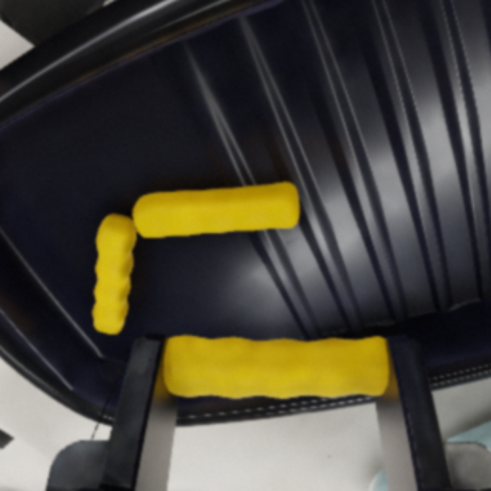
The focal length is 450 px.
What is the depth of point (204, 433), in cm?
23.9
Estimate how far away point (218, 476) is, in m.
0.27
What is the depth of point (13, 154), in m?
0.14
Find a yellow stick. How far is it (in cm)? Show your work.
Location: (362, 361)
Opposite edges: (164, 367), (387, 367)
Apparent size = 387 − 164 = 223 px
Real size ≈ 4.8 cm
Distance from the camera = focal length × real size ÷ apparent size = 450 × 4.8 ÷ 223 = 9.7 cm
